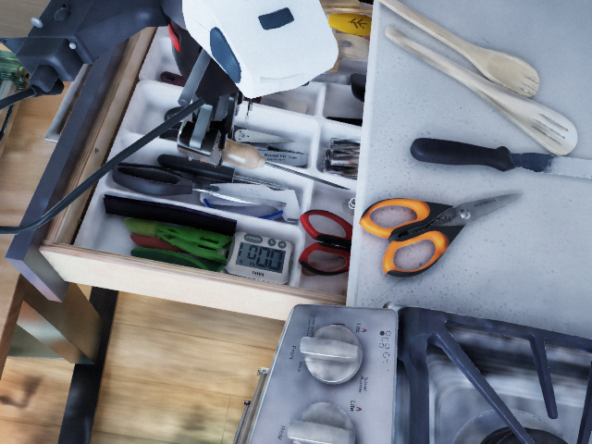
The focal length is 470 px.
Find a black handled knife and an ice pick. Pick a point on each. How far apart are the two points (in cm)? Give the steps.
Black handled knife: pixel (469, 153), depth ≈ 57.4 cm
Ice pick: pixel (242, 159), depth ≈ 46.5 cm
Offset in the image plane ≈ 26.3 cm
Depth offset = 57.4 - 46.5 = 10.9 cm
Distance = √(offset in the image plane² + depth offset²) = √(26.3² + 10.9²) = 28.5 cm
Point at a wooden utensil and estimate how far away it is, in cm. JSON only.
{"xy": [548, 132], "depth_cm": 62.6}
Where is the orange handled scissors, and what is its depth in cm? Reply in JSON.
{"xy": [474, 213], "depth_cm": 55.0}
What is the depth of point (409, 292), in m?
0.500
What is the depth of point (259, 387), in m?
0.562
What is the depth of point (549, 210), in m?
0.578
